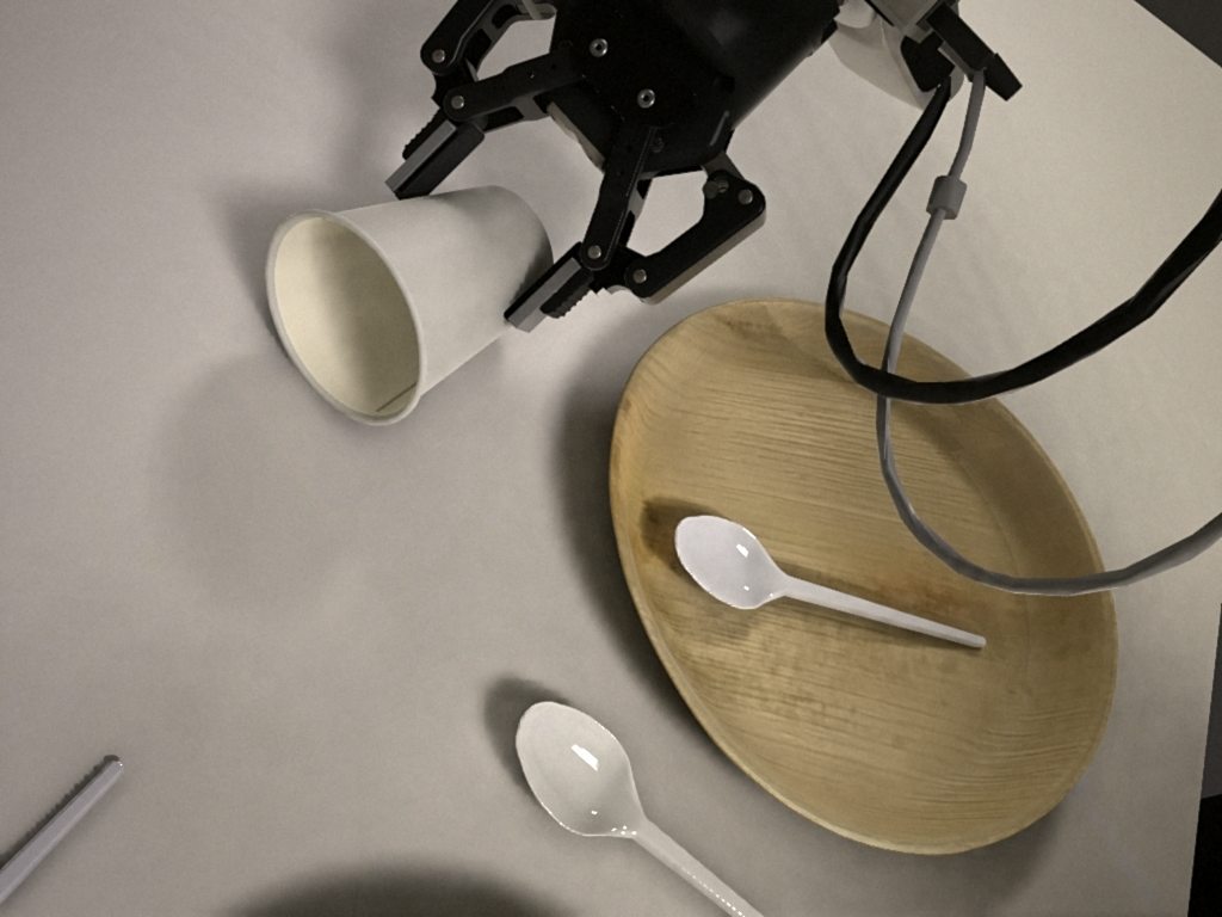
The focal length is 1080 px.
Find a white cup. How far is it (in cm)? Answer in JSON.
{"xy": [443, 282], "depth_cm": 37.6}
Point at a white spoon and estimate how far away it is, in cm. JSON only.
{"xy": [575, 765], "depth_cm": 38.4}
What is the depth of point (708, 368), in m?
0.490
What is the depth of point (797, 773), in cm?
41.7
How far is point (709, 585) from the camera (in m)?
0.433
